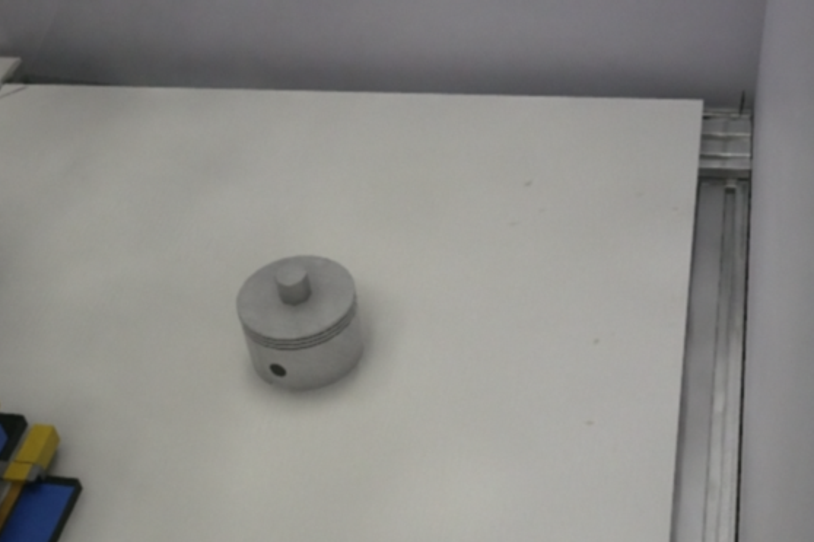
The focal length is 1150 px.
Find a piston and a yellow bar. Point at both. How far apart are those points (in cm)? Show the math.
Piston: at (327, 344), depth ≈ 79.6 cm
Yellow bar: at (15, 488), depth ≈ 76.8 cm
Gap across the image ≈ 23.0 cm
Depth gap = 79.6 - 76.8 = 2.8 cm
Distance = sqrt(gap across the image^2 + depth gap^2) = sqrt(23.0^2 + 2.8^2) = 23.2 cm
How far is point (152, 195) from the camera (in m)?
1.019
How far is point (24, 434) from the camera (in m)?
0.828
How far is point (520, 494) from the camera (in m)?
0.731
